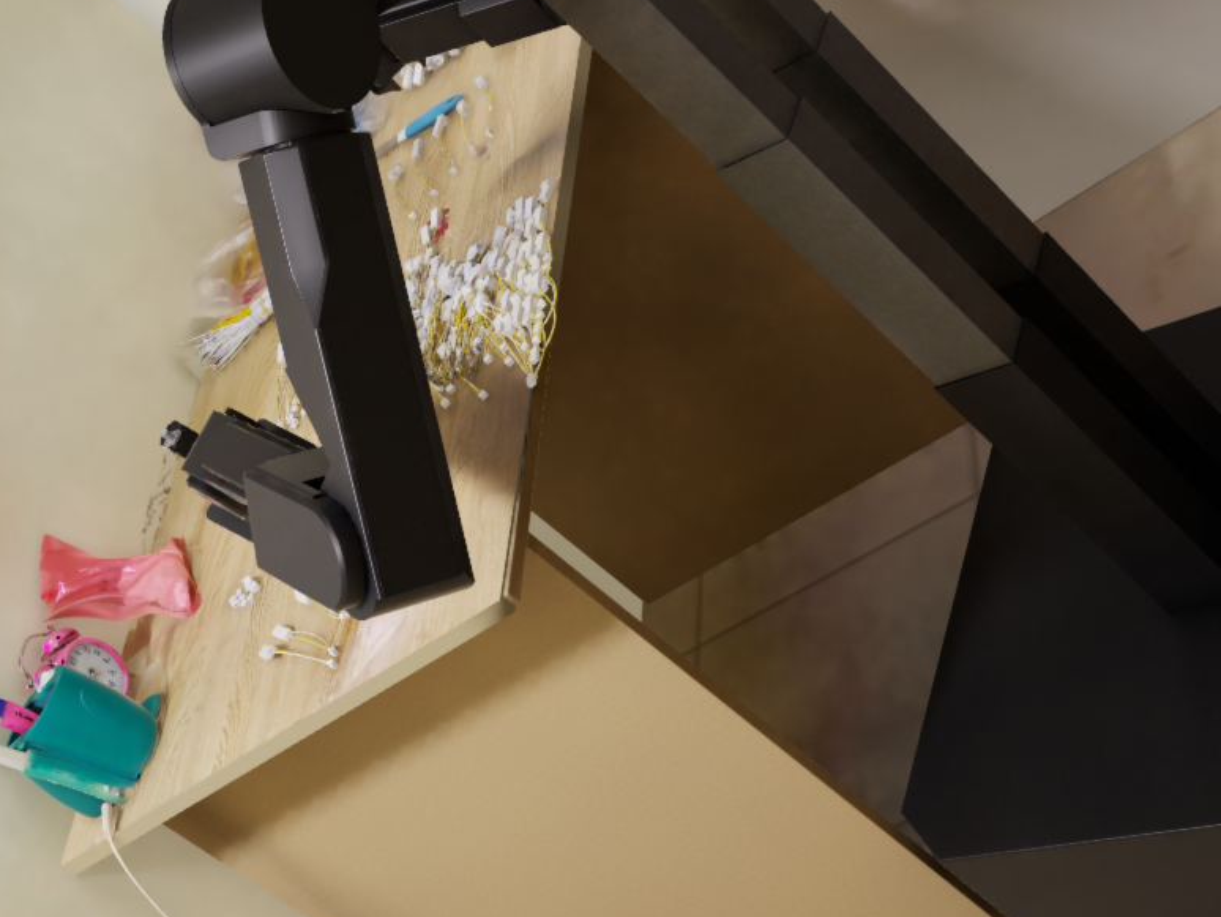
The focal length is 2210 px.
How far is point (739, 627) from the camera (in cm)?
291.9
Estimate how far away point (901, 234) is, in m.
1.727
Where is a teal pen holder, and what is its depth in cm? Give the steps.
Location: (79, 712)
Opposite edges: (53, 798), (109, 686)
Apparent span = sqrt((109 - 53)**2 + (798 - 686)**2) = 125 px
Real span ~ 11.9 cm
Distance = focal length * real span / apparent span = 2210 * 11.9 / 125 = 210.4 cm
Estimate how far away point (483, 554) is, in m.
1.870
